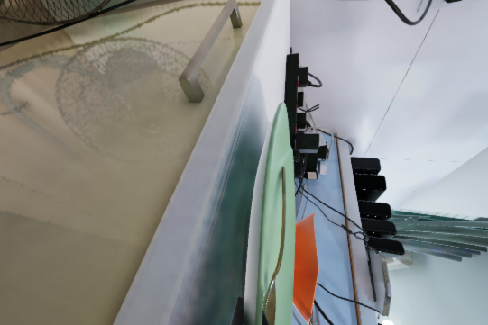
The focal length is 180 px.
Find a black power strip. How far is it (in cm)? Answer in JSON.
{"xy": [292, 73], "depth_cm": 44.7}
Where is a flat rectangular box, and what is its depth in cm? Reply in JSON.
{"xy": [382, 294], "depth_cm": 44.5}
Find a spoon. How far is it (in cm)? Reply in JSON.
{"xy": [271, 307], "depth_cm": 14.1}
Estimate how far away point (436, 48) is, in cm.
51.6
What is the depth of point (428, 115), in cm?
68.2
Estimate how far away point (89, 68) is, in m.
0.283
